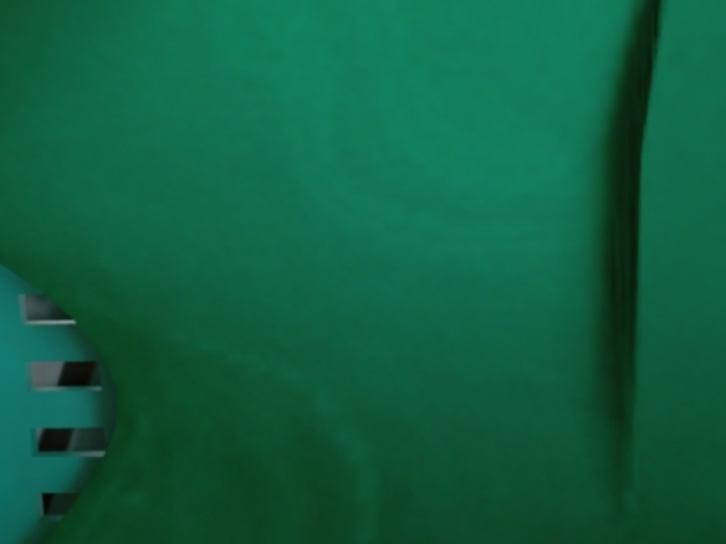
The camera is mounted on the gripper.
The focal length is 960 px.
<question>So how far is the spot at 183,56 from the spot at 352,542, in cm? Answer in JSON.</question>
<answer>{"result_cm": 5}</answer>
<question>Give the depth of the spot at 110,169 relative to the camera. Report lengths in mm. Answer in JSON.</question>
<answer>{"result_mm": 76}</answer>
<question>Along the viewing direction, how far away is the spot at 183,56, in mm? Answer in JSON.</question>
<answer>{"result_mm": 66}</answer>
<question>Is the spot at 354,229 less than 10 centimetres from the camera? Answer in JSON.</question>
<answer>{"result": true}</answer>
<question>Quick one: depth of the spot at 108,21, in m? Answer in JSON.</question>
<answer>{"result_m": 0.06}</answer>
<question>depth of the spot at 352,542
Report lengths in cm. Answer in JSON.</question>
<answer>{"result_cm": 9}</answer>
